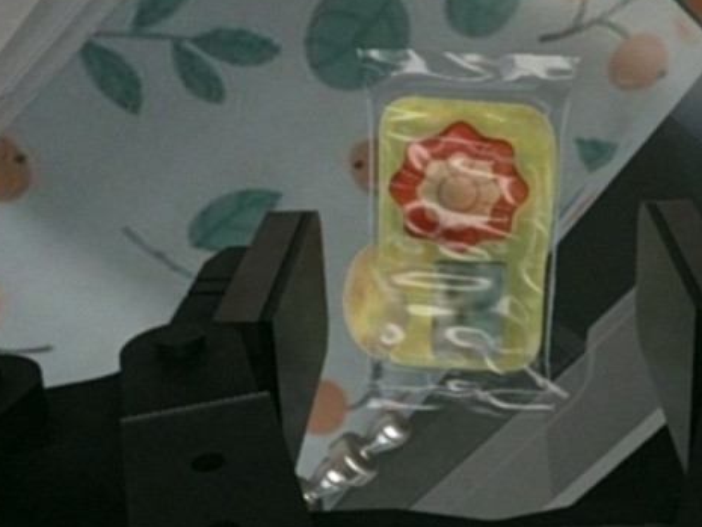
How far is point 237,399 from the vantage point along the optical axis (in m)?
0.096

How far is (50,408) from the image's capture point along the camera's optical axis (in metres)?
0.118

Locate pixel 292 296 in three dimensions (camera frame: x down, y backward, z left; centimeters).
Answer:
(0.4, -13.5, 0.7)

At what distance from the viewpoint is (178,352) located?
4.51 inches

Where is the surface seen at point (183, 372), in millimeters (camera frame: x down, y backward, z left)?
(10, -112, 16)

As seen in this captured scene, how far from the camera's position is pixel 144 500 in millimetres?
84

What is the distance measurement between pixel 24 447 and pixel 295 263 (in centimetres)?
3.9

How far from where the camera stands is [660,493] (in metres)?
0.480

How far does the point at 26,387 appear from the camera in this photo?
0.112 meters

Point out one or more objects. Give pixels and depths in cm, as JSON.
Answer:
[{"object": "yellow packet", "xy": [458, 141], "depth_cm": 19.0}]

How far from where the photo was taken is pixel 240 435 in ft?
0.298

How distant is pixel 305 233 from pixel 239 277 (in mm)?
15

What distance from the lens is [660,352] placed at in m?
0.140
